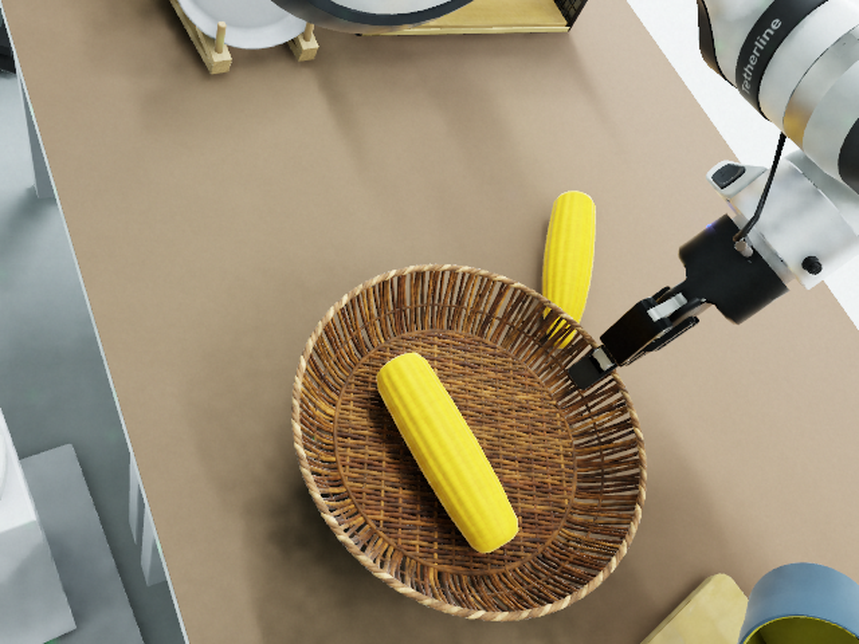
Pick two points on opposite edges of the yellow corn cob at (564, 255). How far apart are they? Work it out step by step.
True size ≈ 4.8 cm
Edges: (543, 253), (592, 258)
Size in pixels = √((592 − 543)² + (258 − 253)²) = 49 px
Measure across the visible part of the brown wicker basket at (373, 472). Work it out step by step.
True size ≈ 27.7 cm
Edges: (357, 287), (580, 599)
Size in pixels = √((580 − 357)² + (599 − 287)²) = 384 px
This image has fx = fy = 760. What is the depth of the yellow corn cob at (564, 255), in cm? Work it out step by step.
Depth = focal length × true size ÷ size in pixels = 760 × 4.8 ÷ 49 = 74.4 cm
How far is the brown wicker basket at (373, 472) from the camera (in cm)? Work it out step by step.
Depth = focal length × true size ÷ size in pixels = 760 × 27.7 ÷ 384 = 54.8 cm
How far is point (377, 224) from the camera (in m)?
0.74
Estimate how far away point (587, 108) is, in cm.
93.7
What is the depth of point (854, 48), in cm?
43.4
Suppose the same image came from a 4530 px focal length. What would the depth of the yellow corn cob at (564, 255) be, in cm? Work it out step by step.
Depth = focal length × true size ÷ size in pixels = 4530 × 4.8 ÷ 49 = 443.8 cm
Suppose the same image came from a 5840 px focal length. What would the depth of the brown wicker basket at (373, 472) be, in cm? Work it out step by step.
Depth = focal length × true size ÷ size in pixels = 5840 × 27.7 ÷ 384 = 421.3 cm
